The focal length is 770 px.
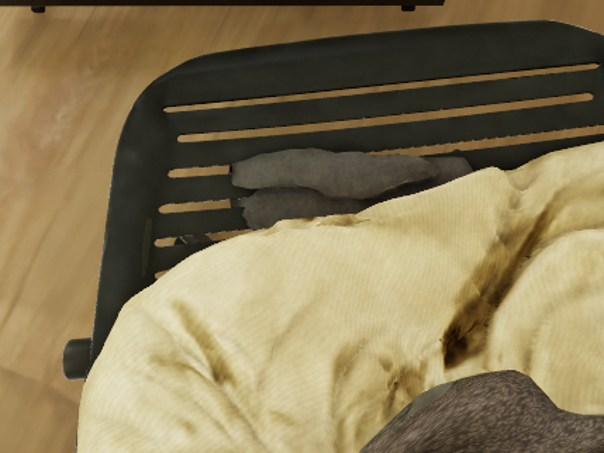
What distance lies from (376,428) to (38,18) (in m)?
0.876

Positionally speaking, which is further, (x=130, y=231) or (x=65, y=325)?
(x=65, y=325)

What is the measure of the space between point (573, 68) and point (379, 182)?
2.126ft

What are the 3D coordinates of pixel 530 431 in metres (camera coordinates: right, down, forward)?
(0.103, 0.093, 0.353)

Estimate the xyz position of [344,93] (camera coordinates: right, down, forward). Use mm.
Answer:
(59, -186, 1079)

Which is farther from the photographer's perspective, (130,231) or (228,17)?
(228,17)

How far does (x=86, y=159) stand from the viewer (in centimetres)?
106.5

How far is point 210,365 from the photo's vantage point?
1.573 feet

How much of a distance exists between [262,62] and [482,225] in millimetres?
202

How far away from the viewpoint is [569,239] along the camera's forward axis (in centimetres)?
50.6

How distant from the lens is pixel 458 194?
52.7 centimetres

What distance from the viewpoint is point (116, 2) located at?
1.035 metres

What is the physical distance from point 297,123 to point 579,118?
204 millimetres

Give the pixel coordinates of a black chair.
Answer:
[135,251]

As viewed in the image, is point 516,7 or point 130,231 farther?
point 516,7

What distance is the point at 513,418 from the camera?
355 millimetres

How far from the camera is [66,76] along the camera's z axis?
1091mm

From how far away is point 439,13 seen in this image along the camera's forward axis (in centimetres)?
110.2
